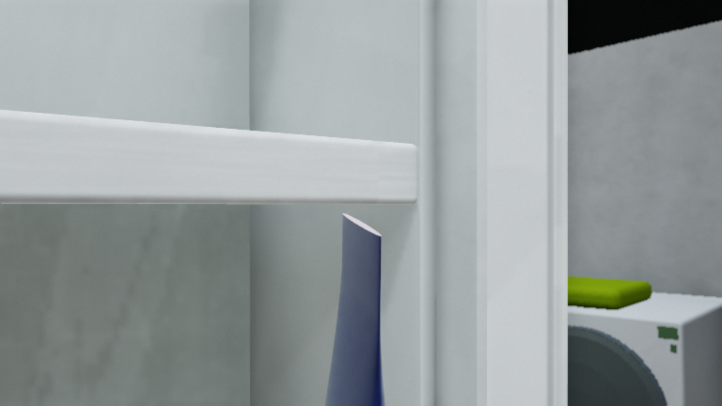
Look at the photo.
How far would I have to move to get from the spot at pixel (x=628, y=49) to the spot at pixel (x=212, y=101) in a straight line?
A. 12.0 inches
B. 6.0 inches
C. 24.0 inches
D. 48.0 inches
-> B.
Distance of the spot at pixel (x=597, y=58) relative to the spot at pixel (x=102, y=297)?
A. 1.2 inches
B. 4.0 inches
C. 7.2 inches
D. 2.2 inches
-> C.
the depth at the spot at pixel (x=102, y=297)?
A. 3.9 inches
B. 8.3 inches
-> B.
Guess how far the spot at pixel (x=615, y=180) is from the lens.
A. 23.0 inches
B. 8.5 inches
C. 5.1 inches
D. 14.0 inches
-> B.
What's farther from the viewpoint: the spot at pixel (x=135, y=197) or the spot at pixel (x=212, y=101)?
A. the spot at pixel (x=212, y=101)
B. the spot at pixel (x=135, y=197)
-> A.
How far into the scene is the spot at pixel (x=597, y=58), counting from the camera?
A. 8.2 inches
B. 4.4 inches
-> A.
